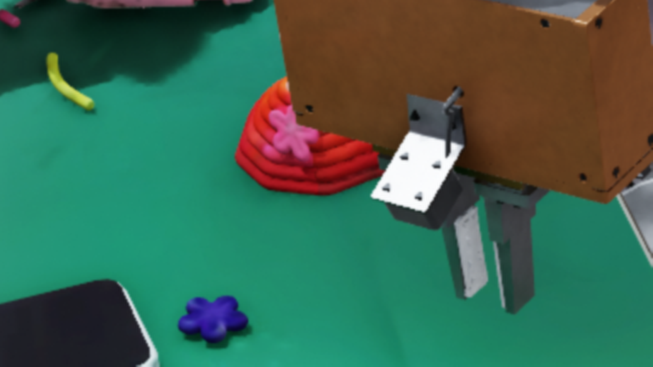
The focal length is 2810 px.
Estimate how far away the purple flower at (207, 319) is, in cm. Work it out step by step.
Real size ≈ 3.2 cm
Endpoints: (178, 322), (247, 317)
Size in pixels = sqrt((247 - 178)^2 + (322 - 317)^2) = 69 px
Distance from the camera = focal length * real size / size in pixels = 2810 * 3.2 / 69 = 130.3 cm
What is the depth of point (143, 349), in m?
1.291
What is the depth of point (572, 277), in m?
1.320
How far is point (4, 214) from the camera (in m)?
1.414
